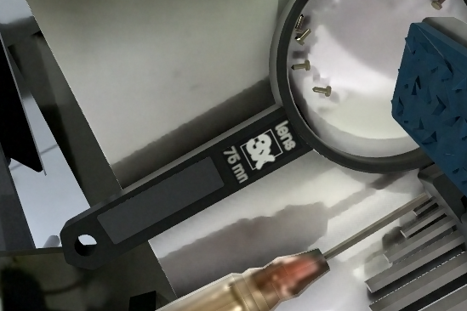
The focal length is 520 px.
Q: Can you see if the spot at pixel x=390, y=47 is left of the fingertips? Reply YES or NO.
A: NO
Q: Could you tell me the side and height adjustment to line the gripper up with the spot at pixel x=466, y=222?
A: 12.0 centimeters right and 8.9 centimeters down
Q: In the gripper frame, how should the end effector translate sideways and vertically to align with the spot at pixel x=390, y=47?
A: 9.0 centimeters right and 3.0 centimeters down
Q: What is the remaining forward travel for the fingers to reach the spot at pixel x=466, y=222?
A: 6.9 centimeters
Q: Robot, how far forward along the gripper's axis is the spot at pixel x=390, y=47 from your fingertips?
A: 10.0 centimeters
